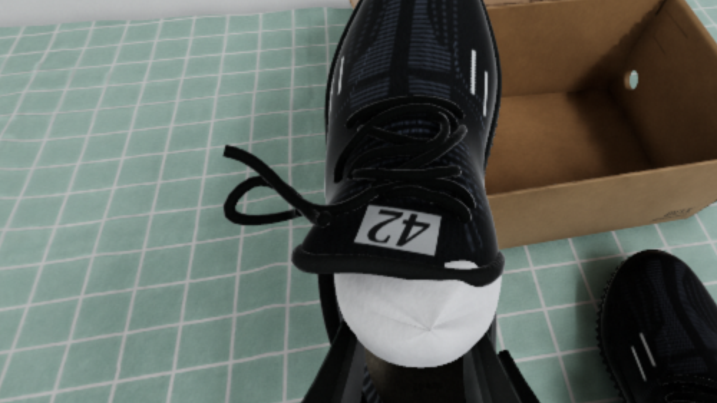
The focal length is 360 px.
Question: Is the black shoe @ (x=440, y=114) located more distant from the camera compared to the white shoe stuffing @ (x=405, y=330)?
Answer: Yes.

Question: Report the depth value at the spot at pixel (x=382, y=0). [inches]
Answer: It's about 7.1 in away.

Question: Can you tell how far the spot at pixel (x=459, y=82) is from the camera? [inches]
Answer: Looks like 6.4 in.

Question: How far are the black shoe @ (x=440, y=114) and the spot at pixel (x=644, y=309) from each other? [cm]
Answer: Approximately 26.4 cm.

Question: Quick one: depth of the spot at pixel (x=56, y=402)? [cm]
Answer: Close to 36.0 cm.

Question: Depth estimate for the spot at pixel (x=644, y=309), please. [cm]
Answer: Roughly 26.1 cm from the viewpoint.

